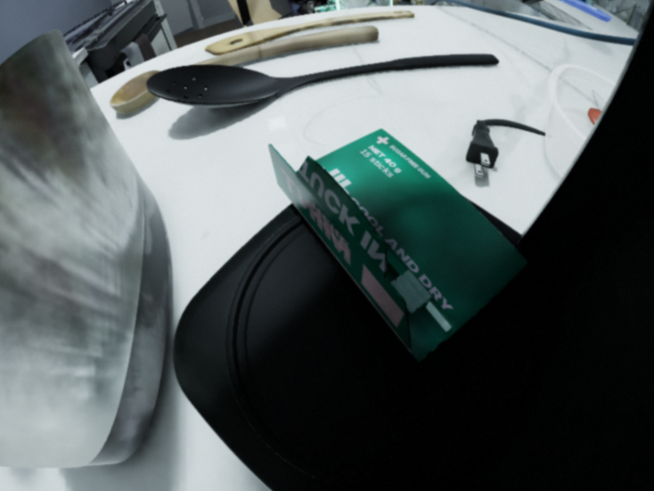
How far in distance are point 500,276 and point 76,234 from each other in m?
0.157

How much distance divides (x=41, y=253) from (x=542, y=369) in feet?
0.576

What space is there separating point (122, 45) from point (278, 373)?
128.9 cm

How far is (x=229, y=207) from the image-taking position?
0.197 meters

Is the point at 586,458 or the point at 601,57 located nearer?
the point at 586,458

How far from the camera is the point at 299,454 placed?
0.081m

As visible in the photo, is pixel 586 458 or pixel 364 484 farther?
pixel 364 484

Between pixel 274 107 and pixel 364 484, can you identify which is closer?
pixel 364 484

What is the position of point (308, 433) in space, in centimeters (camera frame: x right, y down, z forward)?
(-0.6, 5.9, 8.4)

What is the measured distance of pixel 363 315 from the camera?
0.103 meters

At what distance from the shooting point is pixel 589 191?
71 millimetres

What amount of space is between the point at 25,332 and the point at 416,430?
0.129 m

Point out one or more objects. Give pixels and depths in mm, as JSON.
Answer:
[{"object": "wooden ladle", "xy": [318, 39], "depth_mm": 296}, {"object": "black slotted spoon", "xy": [210, 77], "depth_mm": 254}, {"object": "green packet", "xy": [435, 268], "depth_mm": 99}, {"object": "black power plug", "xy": [483, 151], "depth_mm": 187}, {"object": "wooden spatula", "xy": [222, 48], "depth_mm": 335}]

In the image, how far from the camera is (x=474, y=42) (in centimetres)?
31.0

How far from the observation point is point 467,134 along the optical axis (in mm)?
215

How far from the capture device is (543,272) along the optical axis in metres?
0.104

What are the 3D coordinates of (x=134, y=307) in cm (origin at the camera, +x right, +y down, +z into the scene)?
(-9.2, 3.0, 12.6)

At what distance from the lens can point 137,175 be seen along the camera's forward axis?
17.1cm
